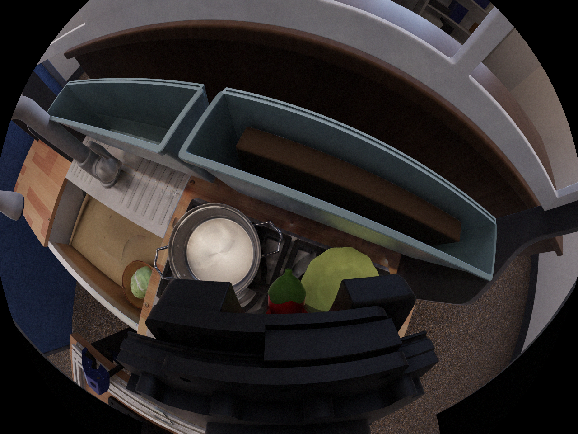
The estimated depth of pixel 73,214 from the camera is 28.1 centimeters.
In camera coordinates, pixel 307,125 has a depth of 11.5 centimeters.
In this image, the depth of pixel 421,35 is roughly 21.4 centimeters.
